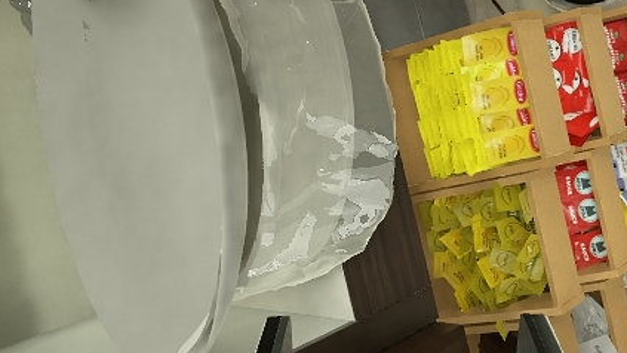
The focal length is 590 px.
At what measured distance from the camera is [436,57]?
2.070 feet

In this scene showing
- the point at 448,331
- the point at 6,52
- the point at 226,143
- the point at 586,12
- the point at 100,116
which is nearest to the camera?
the point at 226,143

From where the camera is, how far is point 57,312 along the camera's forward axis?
0.53 meters

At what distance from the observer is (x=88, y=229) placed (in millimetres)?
380

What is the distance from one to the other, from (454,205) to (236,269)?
481 millimetres

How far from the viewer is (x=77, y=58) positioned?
36.8 cm

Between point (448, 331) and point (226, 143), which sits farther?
point (448, 331)

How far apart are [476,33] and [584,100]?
0.608 ft

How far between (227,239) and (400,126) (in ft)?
1.62

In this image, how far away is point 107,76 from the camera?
13.91 inches

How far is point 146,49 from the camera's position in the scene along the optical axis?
300 mm

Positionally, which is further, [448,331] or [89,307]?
[89,307]

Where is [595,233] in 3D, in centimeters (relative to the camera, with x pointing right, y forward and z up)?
(35.5, 71.1, -7.2)

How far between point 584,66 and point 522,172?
0.17 m

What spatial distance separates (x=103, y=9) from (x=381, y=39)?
491 millimetres

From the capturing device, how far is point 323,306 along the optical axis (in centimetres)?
33.0

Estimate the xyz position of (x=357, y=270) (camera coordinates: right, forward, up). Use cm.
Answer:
(2.4, 31.1, -5.0)

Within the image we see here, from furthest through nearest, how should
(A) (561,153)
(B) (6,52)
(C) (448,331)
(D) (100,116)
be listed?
(A) (561,153)
(B) (6,52)
(D) (100,116)
(C) (448,331)

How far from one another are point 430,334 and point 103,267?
0.20 meters

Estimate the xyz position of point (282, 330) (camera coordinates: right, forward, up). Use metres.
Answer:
(-0.007, 0.145, -0.037)

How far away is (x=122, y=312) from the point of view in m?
0.35

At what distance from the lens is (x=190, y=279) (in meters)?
0.30

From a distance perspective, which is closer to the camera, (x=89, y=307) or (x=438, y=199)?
(x=89, y=307)
